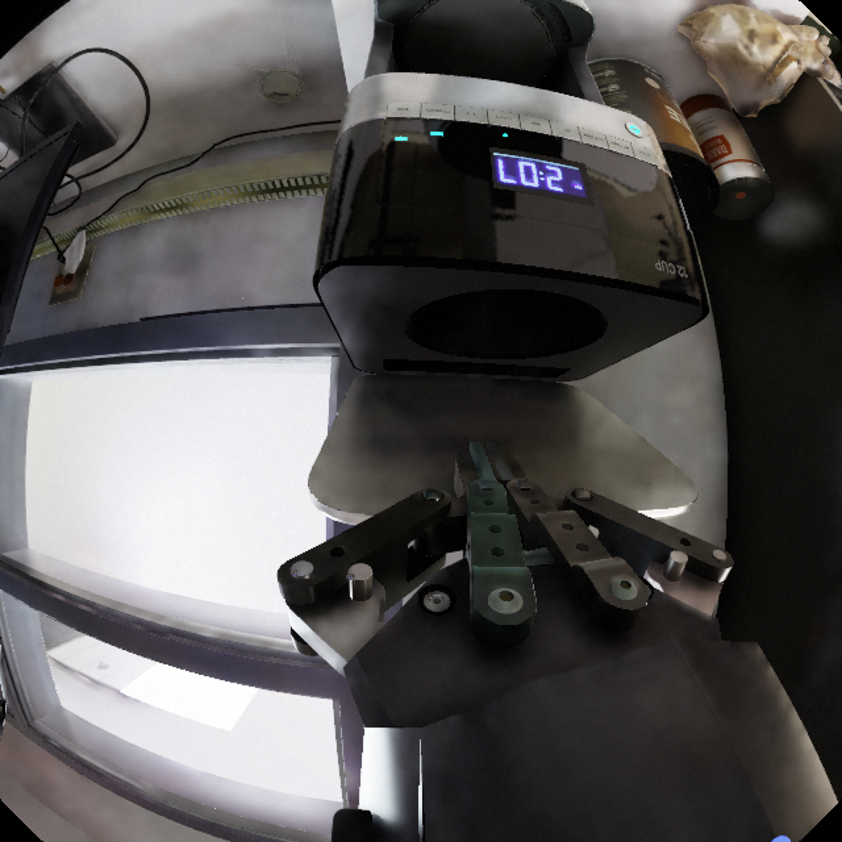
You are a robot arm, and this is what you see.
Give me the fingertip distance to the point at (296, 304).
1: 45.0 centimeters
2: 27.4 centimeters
1
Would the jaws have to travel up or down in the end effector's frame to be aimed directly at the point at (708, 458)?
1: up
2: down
2
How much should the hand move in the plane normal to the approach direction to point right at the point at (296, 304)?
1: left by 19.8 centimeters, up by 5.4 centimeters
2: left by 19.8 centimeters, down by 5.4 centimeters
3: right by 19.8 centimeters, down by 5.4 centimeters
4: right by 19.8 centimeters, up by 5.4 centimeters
1
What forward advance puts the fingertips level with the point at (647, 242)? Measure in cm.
1.1 centimeters
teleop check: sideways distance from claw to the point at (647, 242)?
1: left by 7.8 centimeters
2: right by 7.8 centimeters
2
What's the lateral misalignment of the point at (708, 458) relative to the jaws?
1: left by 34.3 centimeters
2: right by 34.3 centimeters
2
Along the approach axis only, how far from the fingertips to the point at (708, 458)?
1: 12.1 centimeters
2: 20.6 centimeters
2
